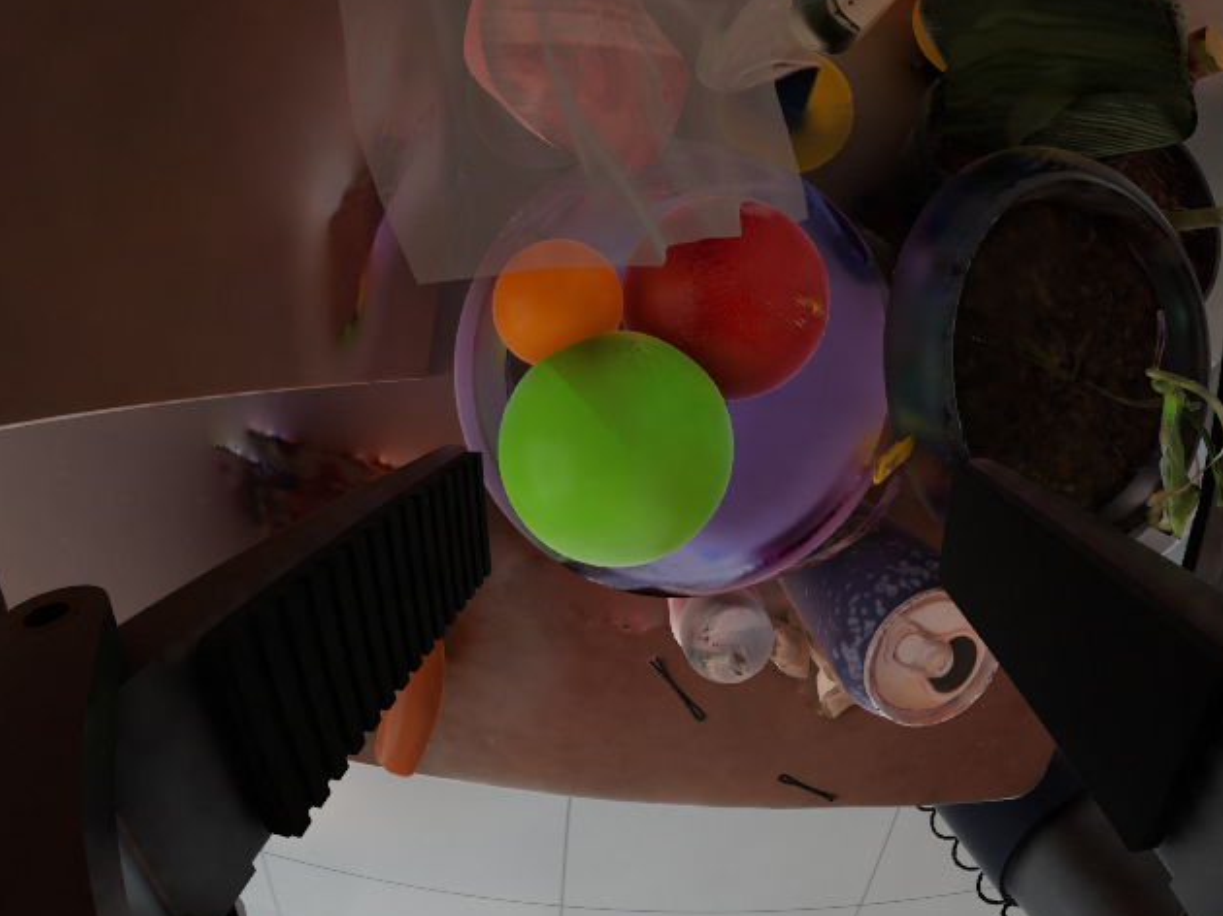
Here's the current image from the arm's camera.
The lime ball seen at (626, 476): how wide in centimetres? Round it. Answer: 7 cm
Determine the distance from the lime ball seen at (626, 476) to the large black plant pot seen at (1101, 354). Give it in centimetres. Round it. Answer: 22 cm
